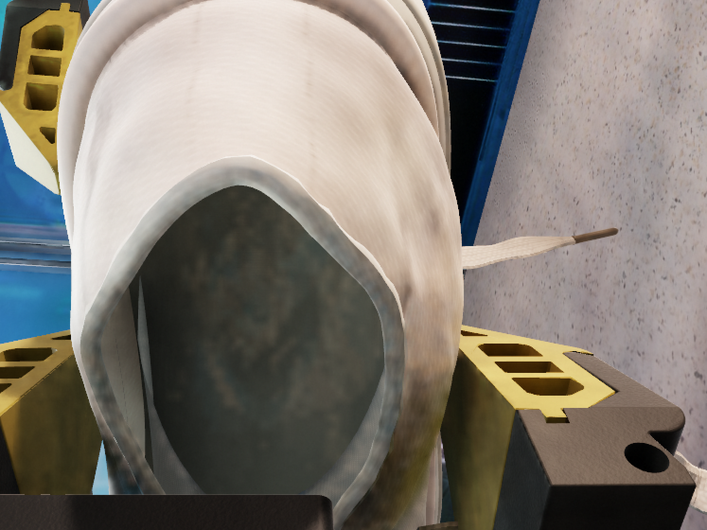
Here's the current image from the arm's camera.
The straight-line distance between the point at 279,339 and the shoelace at pixel 533,246 is 11 cm.
Ranking the shoelace at pixel 533,246 and the point at 308,206 by depth, the farther comes out as the shoelace at pixel 533,246.
In terms of distance to the camera, between the point at 556,5 and the point at 236,12 the larger belongs to the point at 556,5.
Measured from the camera, the point at 415,193 is 11 cm away.
From the viewpoint of this photo, the point at 636,14 is 51 cm away.
The Euclidean distance from the point at 556,5 to the point at 415,193 measures 59 cm.
From where the picture was taken, the point at 437,182 is about 12 cm away.
The depth of the point at 279,339 is 17 cm.
